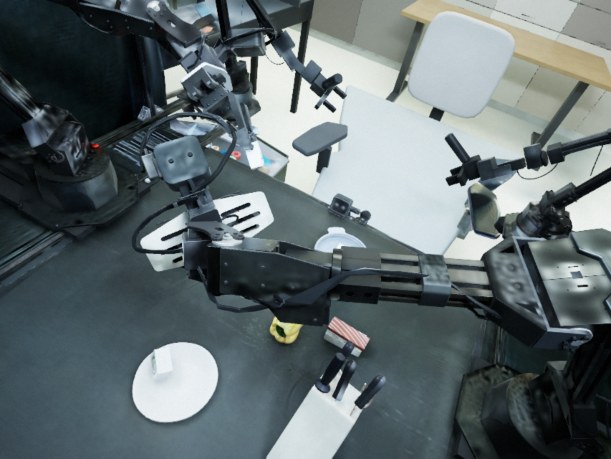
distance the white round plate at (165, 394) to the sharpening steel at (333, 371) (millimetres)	279
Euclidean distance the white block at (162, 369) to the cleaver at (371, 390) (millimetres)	314
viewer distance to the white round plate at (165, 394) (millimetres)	566
